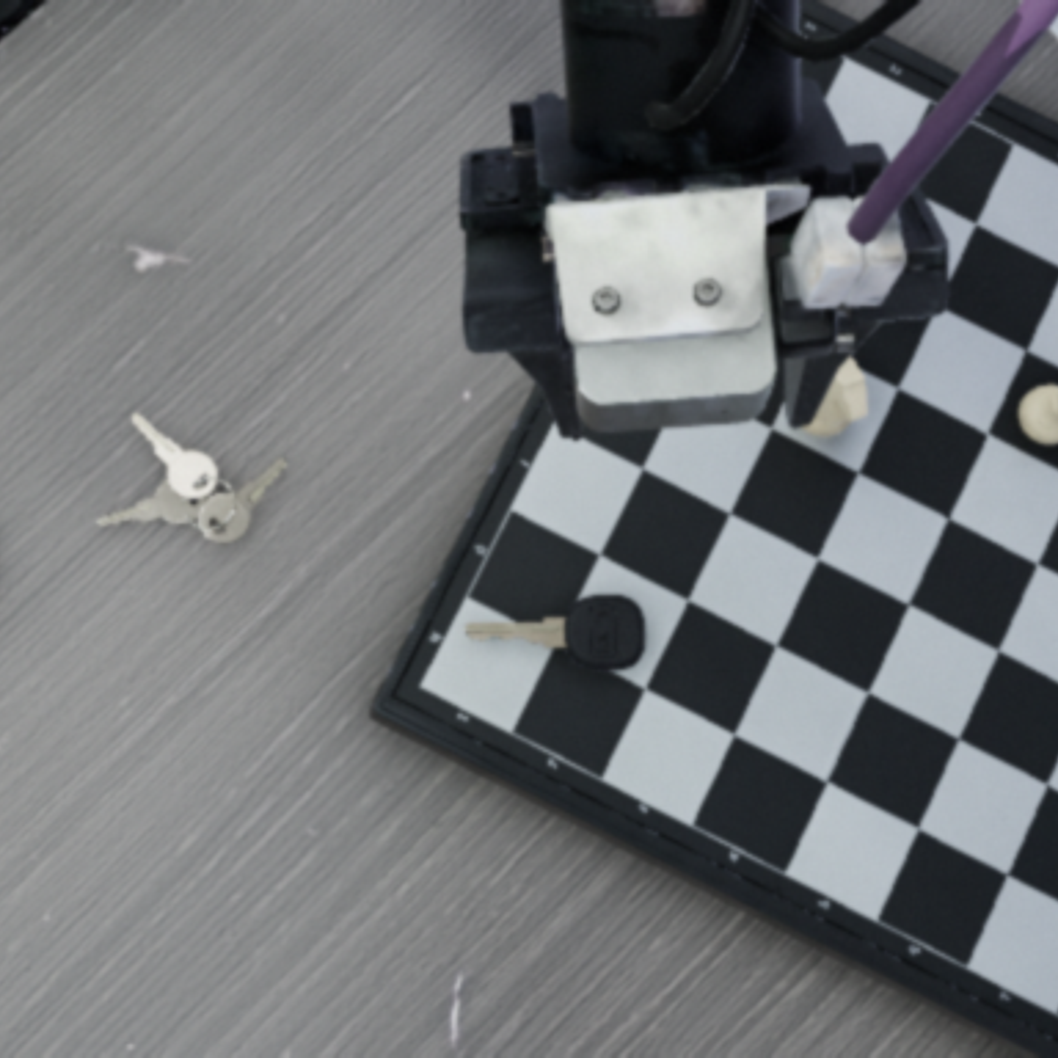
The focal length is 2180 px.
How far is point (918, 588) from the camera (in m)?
0.78
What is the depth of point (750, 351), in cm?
45.6
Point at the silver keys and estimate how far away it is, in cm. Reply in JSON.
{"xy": [232, 513], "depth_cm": 78.4}
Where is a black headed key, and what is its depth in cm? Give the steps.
Pixel: (604, 624)
Edge pixels: (469, 633), (644, 633)
Size in pixels = 644 - 469 = 175 px
True size ≈ 6.2 cm
Distance = focal length × true size / size in pixels = 2180 × 6.2 / 175 = 77.2 cm
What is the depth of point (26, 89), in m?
0.81
